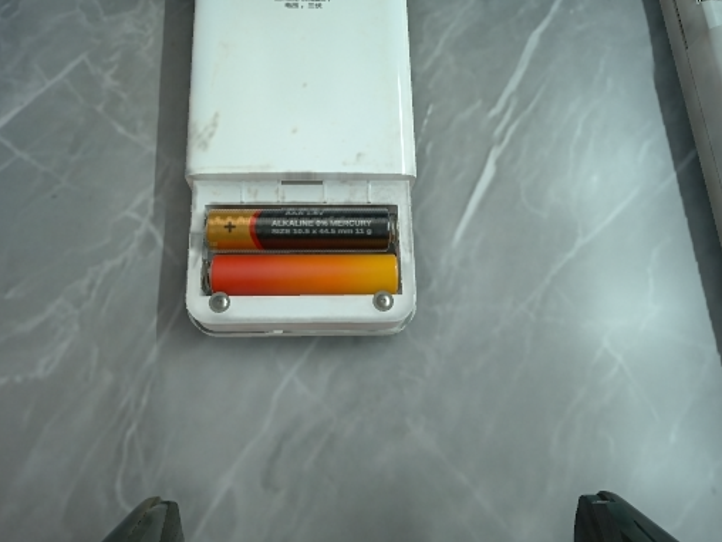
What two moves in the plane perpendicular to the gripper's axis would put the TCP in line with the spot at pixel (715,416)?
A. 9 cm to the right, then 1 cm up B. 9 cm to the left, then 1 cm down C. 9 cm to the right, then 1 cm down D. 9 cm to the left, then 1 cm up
C
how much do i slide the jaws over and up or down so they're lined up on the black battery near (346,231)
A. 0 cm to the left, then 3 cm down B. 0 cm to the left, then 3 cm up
B
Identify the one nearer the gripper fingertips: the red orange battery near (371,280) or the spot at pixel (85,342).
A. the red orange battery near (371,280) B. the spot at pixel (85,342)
A
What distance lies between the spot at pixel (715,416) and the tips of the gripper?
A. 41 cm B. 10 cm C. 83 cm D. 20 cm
B
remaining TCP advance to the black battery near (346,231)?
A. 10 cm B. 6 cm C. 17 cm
B
